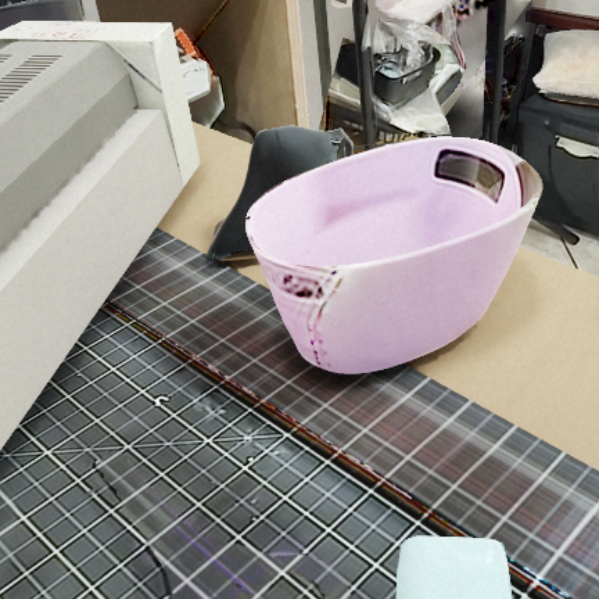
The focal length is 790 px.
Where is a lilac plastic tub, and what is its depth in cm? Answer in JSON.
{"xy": [434, 216], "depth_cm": 44.0}
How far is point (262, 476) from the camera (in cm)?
33.5
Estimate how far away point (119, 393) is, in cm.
37.9
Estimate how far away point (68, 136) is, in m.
0.41
